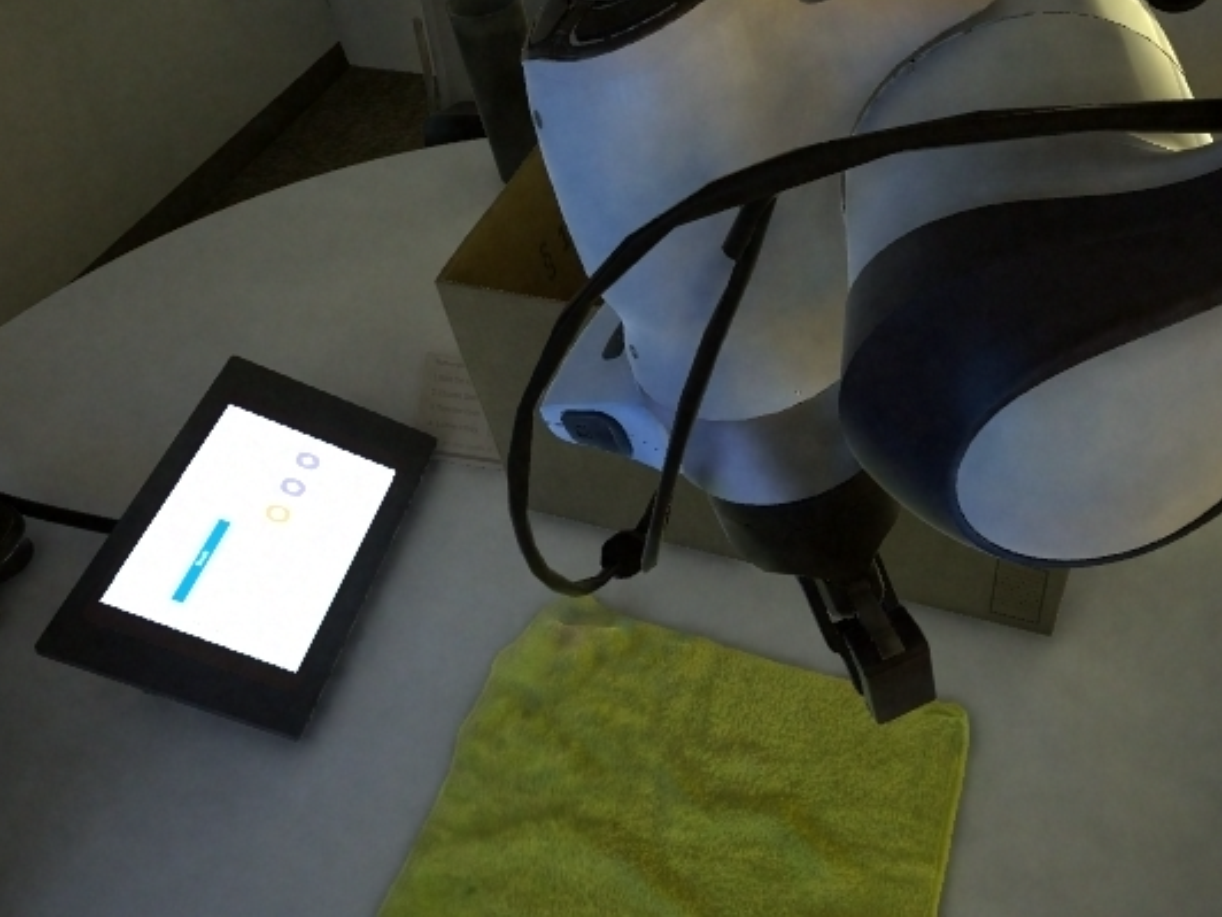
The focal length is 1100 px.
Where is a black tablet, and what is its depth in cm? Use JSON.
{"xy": [233, 511], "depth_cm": 90.6}
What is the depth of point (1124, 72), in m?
0.255
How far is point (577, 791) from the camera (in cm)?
78.0
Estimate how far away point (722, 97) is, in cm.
26.8
